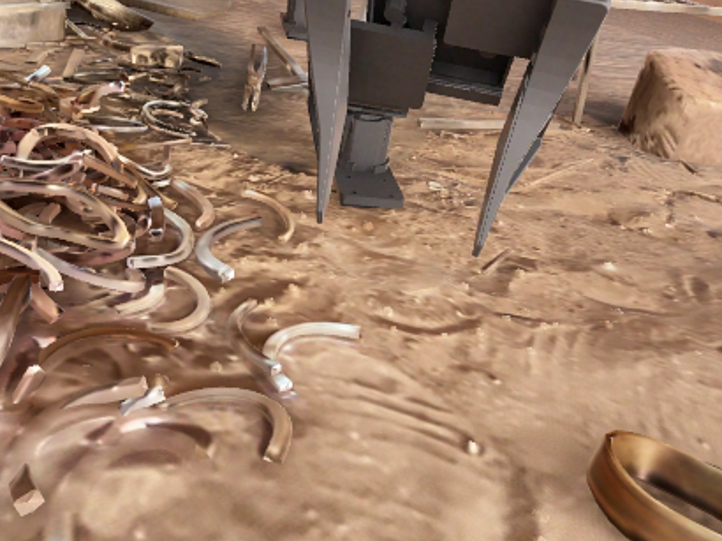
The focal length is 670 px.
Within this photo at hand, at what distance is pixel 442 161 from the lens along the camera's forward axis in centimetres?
91.1

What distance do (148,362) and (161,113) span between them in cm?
51.0

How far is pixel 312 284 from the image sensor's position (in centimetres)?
55.5

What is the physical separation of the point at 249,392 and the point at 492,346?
8.08 inches

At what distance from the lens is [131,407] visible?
37.2 cm

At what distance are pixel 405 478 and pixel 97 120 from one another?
605mm

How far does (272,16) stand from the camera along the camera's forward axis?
152.8 cm

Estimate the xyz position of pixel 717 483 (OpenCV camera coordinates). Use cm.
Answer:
(20.5, 12.2, 38.8)

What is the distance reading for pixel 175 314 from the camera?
1.556 ft

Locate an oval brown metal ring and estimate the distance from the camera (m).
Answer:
[671,533], 0.351 m

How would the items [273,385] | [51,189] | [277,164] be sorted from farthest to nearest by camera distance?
1. [277,164]
2. [51,189]
3. [273,385]

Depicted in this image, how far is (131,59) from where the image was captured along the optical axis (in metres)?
1.024

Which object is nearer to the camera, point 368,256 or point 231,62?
point 368,256

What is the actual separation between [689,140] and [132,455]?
39.66 inches

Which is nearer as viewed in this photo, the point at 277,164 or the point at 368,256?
the point at 368,256

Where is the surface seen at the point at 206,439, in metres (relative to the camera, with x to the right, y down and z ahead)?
(-0.084, 0.092, 0.365)

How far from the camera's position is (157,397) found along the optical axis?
0.379 m

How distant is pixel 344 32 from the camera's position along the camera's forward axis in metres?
0.290
